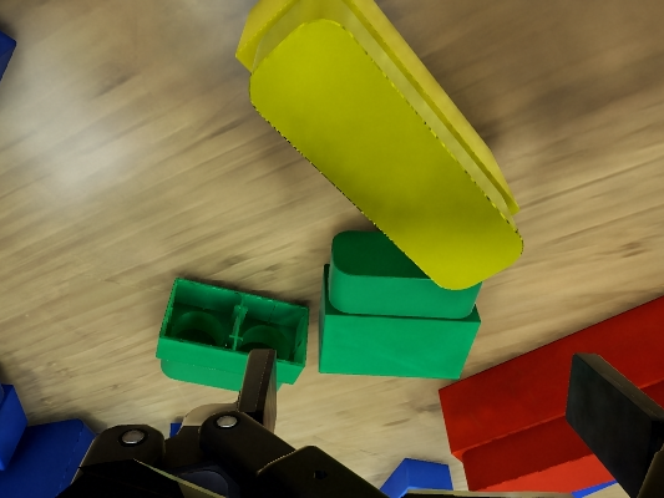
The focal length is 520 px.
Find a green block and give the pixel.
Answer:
[192,333]

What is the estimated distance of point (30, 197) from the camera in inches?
8.14

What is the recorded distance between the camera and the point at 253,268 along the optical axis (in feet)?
0.77

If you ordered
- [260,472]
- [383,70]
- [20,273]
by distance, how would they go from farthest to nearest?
1. [20,273]
2. [383,70]
3. [260,472]

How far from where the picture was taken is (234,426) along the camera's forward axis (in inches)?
4.26

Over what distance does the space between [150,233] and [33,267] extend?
6.1cm

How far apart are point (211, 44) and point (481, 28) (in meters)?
0.09

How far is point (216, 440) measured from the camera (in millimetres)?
104

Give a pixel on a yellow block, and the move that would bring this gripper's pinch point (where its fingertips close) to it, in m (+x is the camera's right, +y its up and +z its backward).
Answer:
[393,108], offset (-0.012, 0.070, 0.047)

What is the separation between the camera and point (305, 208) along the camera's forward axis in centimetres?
21.4

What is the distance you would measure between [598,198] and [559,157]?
1.10 inches

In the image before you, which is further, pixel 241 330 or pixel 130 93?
pixel 241 330

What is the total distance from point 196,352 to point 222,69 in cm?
11.6

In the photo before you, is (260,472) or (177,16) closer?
(260,472)

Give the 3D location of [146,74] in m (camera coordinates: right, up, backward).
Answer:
(-0.063, 0.060, -0.176)

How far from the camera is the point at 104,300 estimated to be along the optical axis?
24.6 cm

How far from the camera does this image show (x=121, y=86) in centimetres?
17.8

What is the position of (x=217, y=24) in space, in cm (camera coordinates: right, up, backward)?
(-3.7, 7.2, -16.6)

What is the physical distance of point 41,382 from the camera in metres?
0.29
